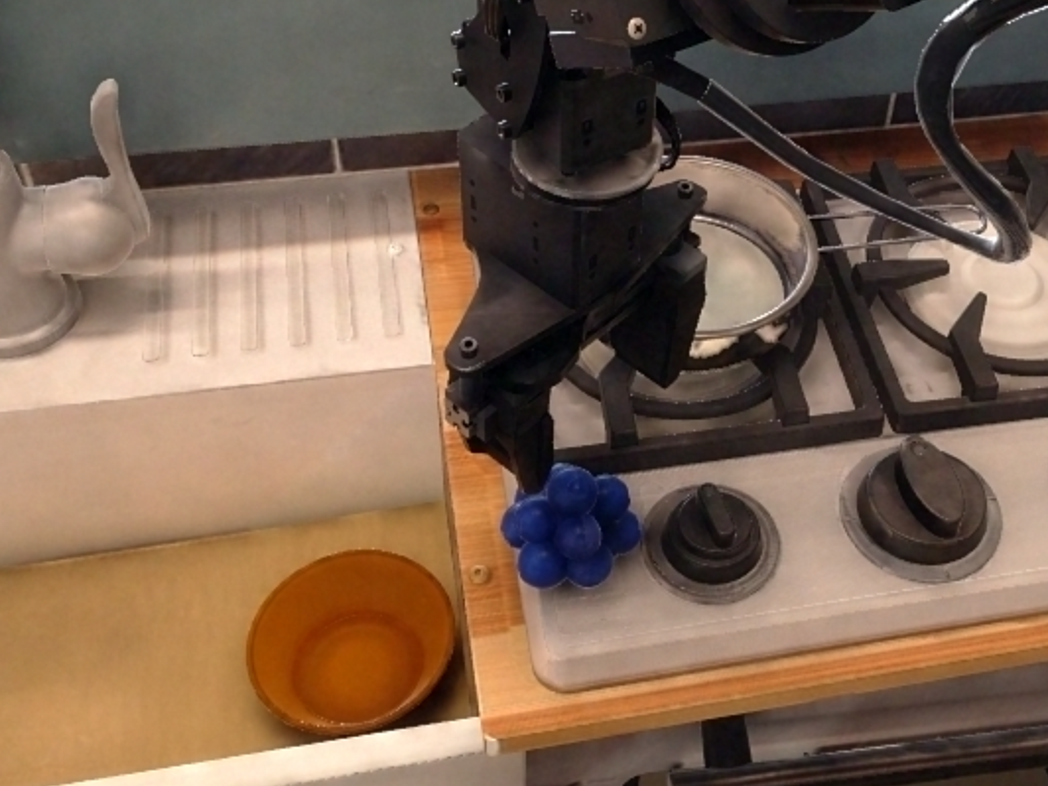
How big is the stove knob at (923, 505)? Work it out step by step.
True span ≈ 4.6 cm
Opposite edges: (867, 472), (981, 539)
Span in pixels = √((981 - 867)² + (539 - 472)²) = 132 px
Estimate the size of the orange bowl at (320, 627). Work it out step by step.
True span ≈ 8.0 cm
Opposite edges: (246, 642), (455, 642)
Span in pixels = 455 - 246 = 209 px
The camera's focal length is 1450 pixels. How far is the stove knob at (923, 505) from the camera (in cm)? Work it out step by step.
Distance = focal length · true span / span in pixels = 1450 · 4.6 / 132 = 50.5 cm
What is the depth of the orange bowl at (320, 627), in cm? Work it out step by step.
Distance = focal length · true span / span in pixels = 1450 · 8.0 / 209 = 55.5 cm
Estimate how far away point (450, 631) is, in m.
0.56
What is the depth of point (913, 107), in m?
0.69
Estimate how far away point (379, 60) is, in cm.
56.1
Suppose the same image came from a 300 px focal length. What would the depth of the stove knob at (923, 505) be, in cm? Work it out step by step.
Distance = focal length · true span / span in pixels = 300 · 4.6 / 132 = 10.5 cm
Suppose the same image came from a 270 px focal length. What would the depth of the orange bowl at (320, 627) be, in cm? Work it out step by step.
Distance = focal length · true span / span in pixels = 270 · 8.0 / 209 = 10.3 cm
